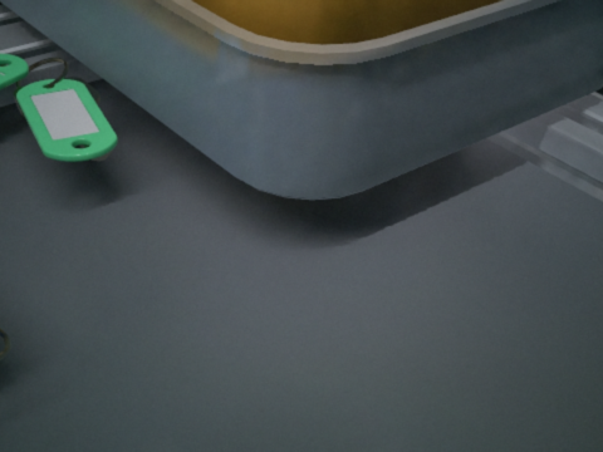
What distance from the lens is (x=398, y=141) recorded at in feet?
0.802

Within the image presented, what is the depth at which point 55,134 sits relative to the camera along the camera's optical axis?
0.260 metres

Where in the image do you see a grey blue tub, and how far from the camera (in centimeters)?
(403, 82), 23.2 centimeters

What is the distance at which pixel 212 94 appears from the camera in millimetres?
240

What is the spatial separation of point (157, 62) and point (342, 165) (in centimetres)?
6.4

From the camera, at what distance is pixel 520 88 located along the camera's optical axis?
27.1 centimetres

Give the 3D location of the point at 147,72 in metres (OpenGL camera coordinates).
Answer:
(-0.045, 0.045, -0.266)

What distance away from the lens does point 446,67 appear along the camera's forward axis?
24.1cm

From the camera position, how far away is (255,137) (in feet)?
0.768

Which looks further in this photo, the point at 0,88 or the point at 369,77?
the point at 0,88

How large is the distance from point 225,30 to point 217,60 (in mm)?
13

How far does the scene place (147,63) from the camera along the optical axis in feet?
0.866

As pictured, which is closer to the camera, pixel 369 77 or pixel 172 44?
pixel 369 77

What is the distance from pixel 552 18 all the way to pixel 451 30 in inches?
1.86

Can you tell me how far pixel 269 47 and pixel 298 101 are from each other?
0.016 m

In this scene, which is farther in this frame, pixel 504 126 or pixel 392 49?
pixel 504 126

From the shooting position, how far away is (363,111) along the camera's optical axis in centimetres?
22.9

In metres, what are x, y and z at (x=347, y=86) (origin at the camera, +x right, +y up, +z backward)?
(0.011, 0.034, -0.222)
